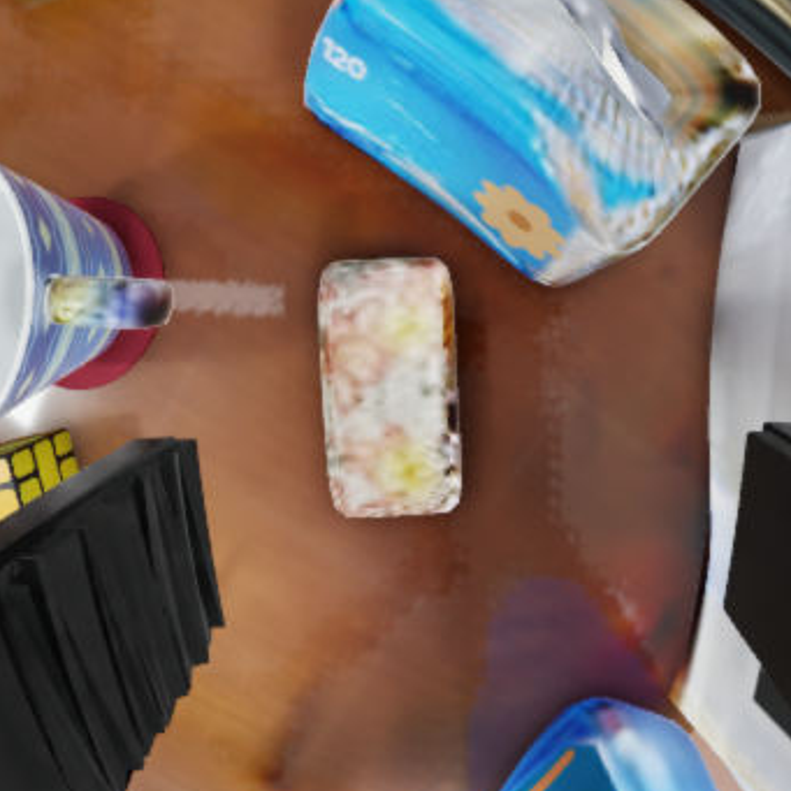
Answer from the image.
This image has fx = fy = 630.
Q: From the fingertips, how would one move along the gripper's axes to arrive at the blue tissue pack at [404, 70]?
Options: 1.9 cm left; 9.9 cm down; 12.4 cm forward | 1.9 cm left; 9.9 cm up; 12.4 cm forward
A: 1.9 cm left; 9.9 cm up; 12.4 cm forward
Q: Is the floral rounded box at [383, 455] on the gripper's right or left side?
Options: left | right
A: left
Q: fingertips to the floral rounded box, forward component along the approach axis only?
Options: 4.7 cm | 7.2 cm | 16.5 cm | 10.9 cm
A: 16.5 cm
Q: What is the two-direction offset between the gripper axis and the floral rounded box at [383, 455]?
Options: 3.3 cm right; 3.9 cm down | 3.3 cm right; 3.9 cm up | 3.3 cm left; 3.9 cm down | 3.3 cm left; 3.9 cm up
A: 3.3 cm left; 3.9 cm down
